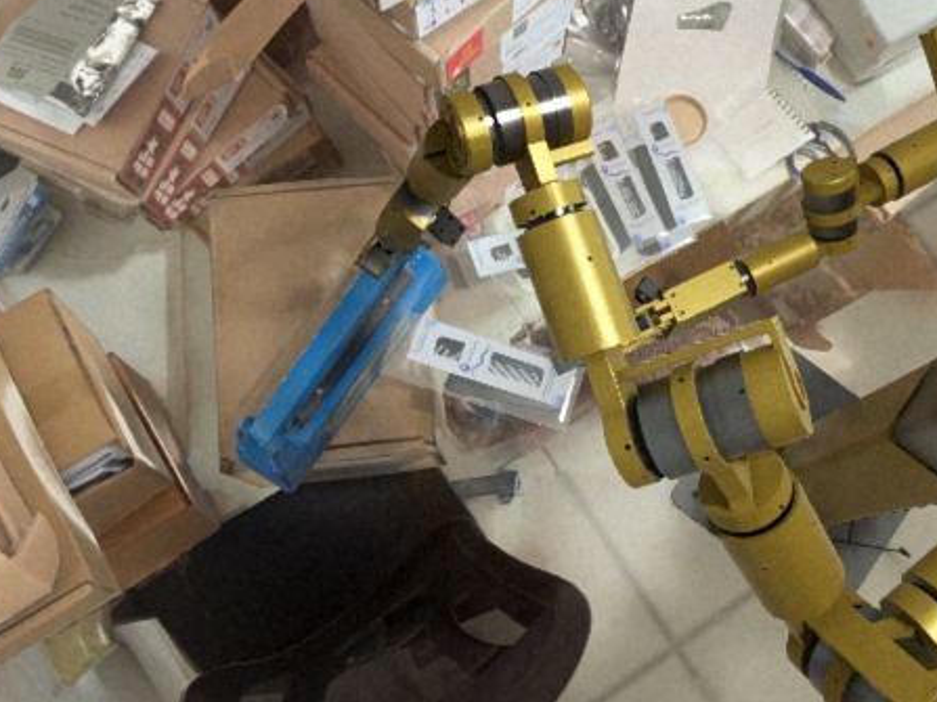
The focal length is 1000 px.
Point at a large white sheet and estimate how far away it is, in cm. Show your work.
Position in the image: (703, 57)
Opposite edges: (629, 30), (771, 57)
Apparent size = √((771 − 629)² + (57 − 30)²) = 145 px
True size ≈ 22.7 cm
Depth = focal length × true size ÷ apparent size = 1000 × 22.7 ÷ 145 = 156.6 cm
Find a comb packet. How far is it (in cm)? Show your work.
Position in the image: (527, 376)
Opposite edges: (389, 340), (576, 400)
Apparent size = √((576 − 389)² + (400 − 340)²) = 196 px
True size ≈ 22.1 cm
Depth = focal length × true size ÷ apparent size = 1000 × 22.1 ÷ 196 = 112.8 cm
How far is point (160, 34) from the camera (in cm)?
110.0
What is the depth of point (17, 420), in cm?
108.0
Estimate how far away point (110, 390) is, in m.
1.17
